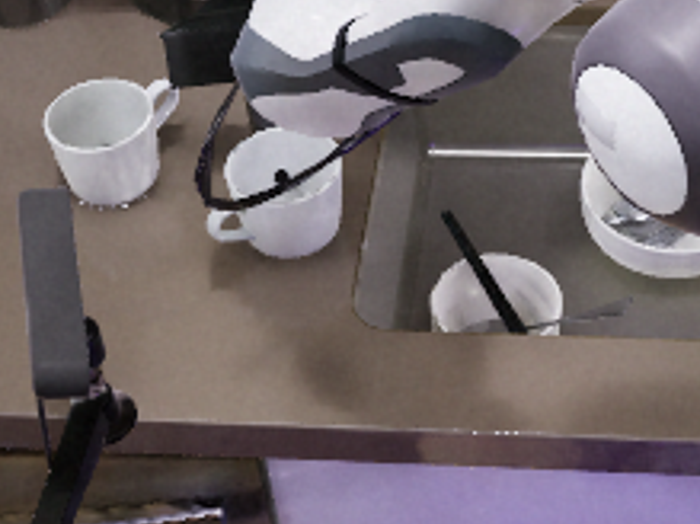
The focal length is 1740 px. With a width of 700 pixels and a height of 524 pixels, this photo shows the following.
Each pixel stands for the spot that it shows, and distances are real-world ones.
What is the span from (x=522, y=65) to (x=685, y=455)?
525 mm

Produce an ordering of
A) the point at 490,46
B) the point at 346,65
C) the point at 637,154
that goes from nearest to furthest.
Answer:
the point at 637,154 < the point at 490,46 < the point at 346,65

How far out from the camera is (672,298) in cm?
155.8

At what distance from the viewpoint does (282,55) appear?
100.1cm

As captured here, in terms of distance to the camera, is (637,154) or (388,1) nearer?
(637,154)

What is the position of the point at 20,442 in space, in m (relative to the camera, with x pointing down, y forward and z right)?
(0.135, 1.307, -0.246)

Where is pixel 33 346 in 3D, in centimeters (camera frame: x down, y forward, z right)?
(5.0, 104.2, -18.8)

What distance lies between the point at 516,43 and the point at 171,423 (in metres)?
0.504

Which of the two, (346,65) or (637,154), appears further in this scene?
(346,65)

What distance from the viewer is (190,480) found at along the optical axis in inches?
52.39

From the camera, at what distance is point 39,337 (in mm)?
1045

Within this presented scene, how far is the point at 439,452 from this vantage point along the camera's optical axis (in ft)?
4.098

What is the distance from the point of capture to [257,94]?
3.368 ft

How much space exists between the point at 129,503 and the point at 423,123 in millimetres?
517

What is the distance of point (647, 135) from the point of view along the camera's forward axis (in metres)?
0.671

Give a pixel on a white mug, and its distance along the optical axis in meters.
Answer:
(123,151), 1.382 meters

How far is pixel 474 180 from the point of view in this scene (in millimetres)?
1675

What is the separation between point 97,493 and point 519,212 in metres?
0.511
